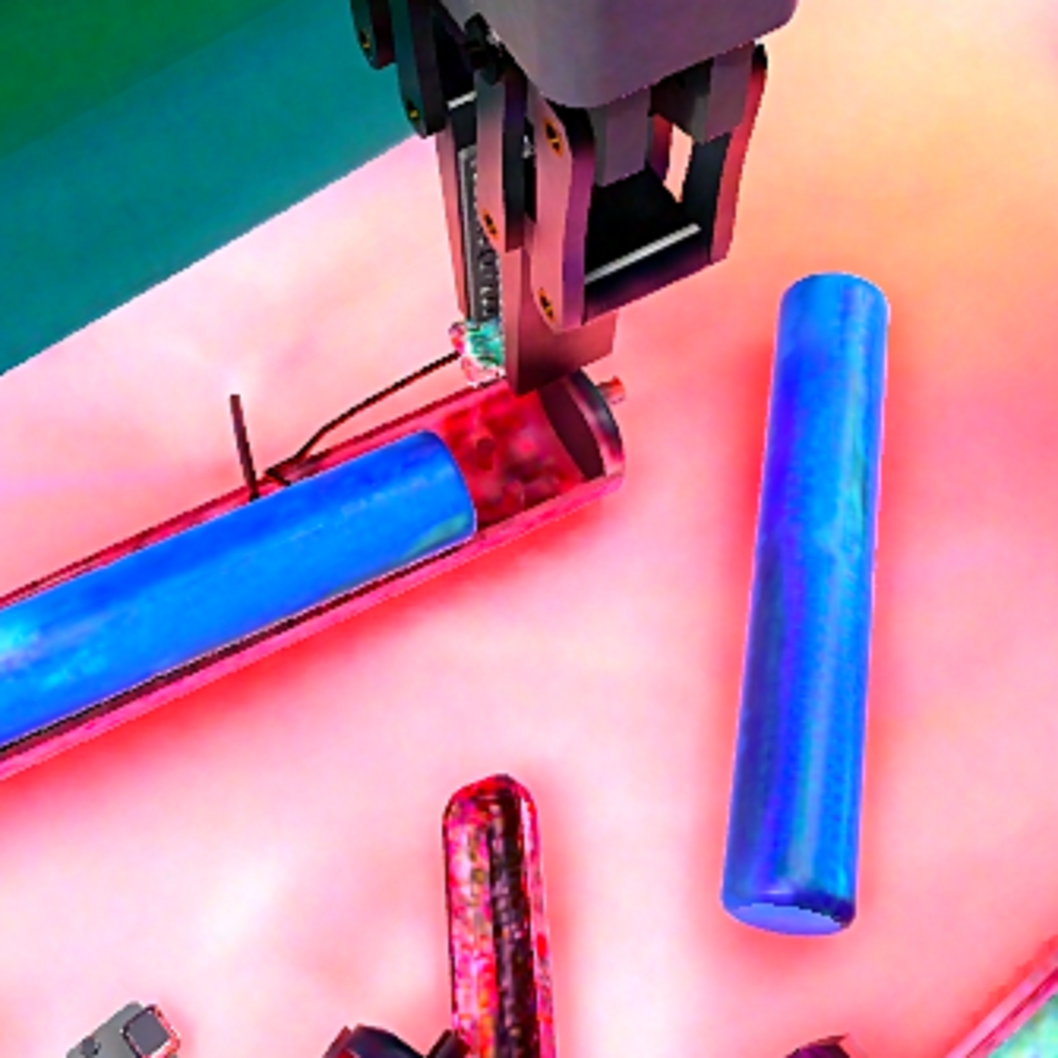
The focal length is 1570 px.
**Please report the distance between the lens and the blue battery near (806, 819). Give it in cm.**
28.6

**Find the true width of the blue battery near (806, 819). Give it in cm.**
2.4

